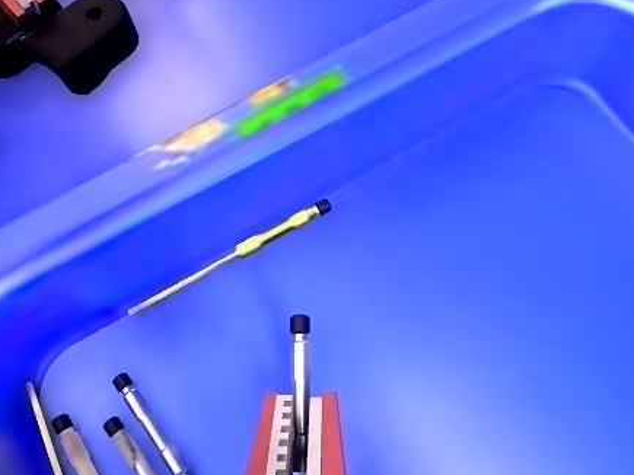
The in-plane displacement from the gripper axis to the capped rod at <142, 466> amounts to 5.8 centimeters to the left and 4.3 centimeters down.
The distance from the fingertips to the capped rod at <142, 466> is 7.5 centimeters.
